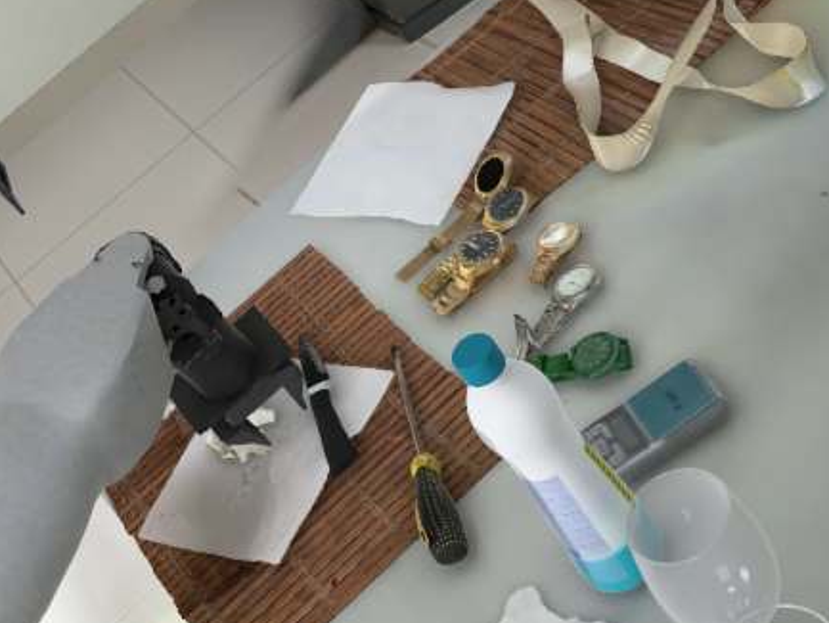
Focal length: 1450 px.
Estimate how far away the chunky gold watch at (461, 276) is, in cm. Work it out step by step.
Actual size ~ 9.3 cm
Endpoints: (432, 306), (503, 235)
Size in pixels = sqrt((503 - 432)**2 + (306 - 235)**2) = 100 px
Depth = focal length * actual size / size in pixels = 1450 * 9.3 / 100 = 134.9 cm
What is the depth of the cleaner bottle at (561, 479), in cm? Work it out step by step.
Actual size ~ 5.4 cm
Endpoints: (534, 500), (597, 453)
Size in pixels = sqrt((597 - 534)**2 + (500 - 453)**2) = 79 px
Depth = focal length * actual size / size in pixels = 1450 * 5.4 / 79 = 99.1 cm
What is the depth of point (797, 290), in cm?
119.3
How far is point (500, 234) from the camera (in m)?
1.358
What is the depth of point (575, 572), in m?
1.115
